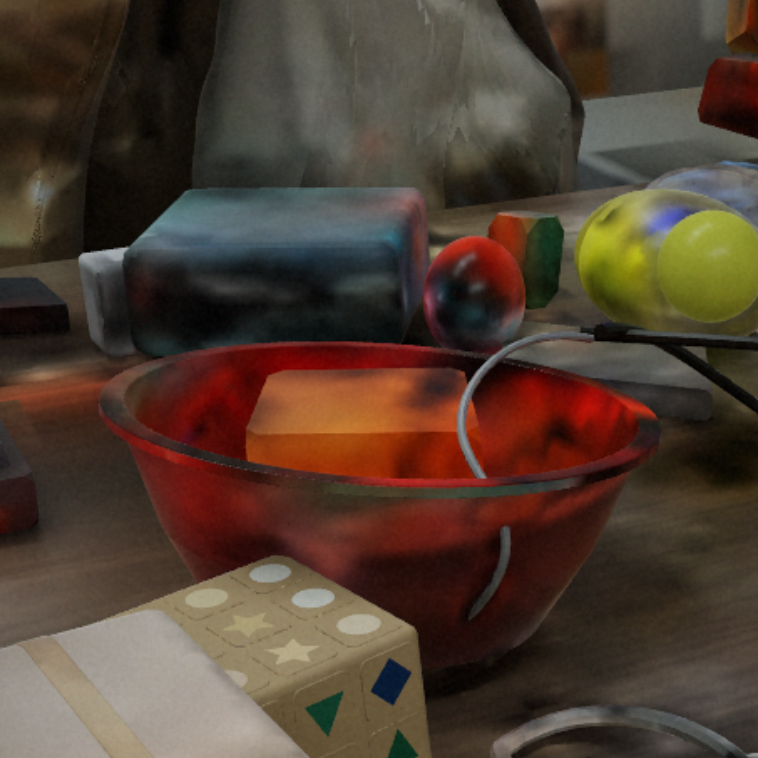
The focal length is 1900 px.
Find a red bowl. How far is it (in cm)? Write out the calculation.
Position in the image: (333, 462)
Edge pixels: (160, 523), (613, 506)
Size in pixels = √((613 - 160)² + (523 - 506)²) = 453 px
Real size ≈ 11.5 cm
Distance from the camera = focal length · real size / size in pixels = 1900 · 11.5 / 453 = 48.2 cm
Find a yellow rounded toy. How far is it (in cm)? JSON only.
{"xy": [673, 260], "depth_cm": 70.9}
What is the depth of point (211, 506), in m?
0.462
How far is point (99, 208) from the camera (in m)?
1.060
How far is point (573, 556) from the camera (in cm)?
49.5
